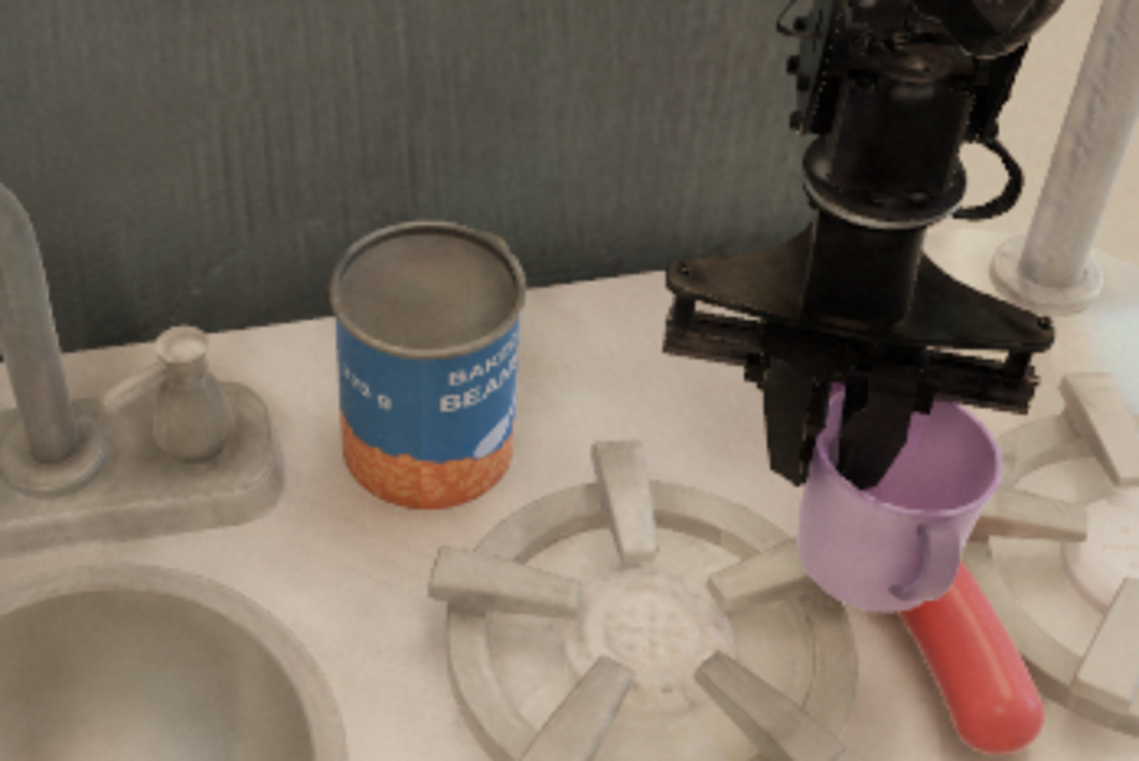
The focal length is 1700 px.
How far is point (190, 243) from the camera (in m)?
0.703
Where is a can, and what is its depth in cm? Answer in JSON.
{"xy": [419, 298], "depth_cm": 56.3}
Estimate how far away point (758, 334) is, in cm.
47.6
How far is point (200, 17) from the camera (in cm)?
62.0
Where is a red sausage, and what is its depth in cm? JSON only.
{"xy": [954, 635], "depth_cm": 52.1}
